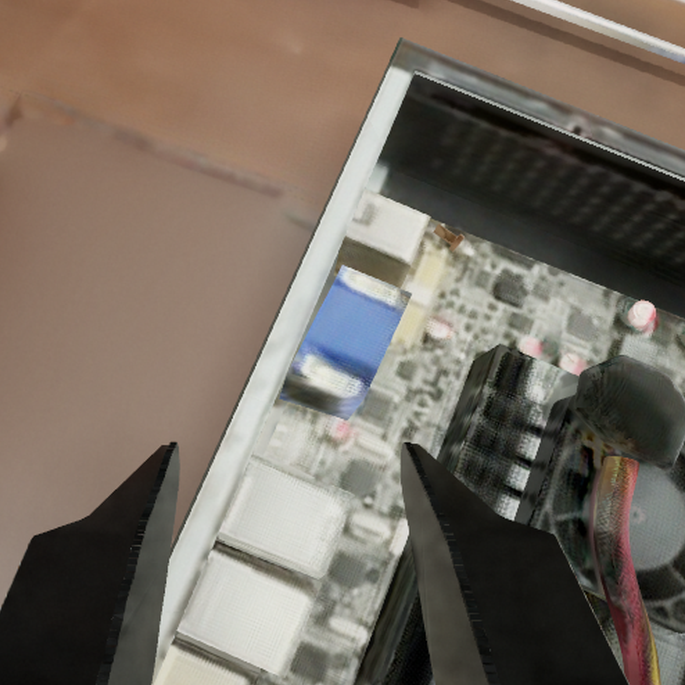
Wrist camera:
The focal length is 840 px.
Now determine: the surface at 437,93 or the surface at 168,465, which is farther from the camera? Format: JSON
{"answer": "surface at 437,93"}
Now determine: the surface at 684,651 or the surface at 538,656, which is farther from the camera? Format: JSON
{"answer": "surface at 684,651"}
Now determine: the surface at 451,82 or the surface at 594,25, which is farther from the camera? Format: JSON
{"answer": "surface at 594,25"}
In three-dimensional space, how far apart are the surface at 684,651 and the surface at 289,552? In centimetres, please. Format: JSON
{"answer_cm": 9.7}
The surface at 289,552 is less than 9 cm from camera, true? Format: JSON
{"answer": false}
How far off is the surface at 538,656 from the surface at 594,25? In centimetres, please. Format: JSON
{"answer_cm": 24.0}
